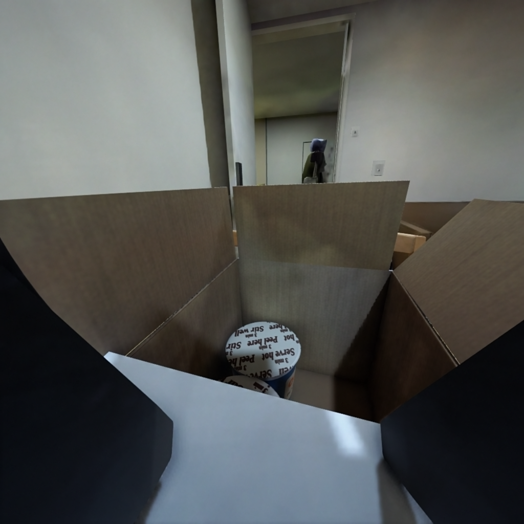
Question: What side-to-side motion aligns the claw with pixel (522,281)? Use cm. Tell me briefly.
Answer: For pixel (522,281): 14.0 cm right.

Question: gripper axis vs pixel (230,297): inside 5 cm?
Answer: No

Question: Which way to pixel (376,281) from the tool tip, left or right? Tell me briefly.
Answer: Hmm, right.

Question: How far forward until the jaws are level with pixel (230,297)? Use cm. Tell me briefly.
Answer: Pixel (230,297) is 20.4 cm ahead.

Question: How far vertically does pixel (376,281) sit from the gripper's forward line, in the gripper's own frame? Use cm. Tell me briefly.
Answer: That's 6.4 cm up, gripper frame.

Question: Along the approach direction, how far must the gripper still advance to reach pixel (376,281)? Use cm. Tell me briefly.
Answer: I'd say 17.1 cm.

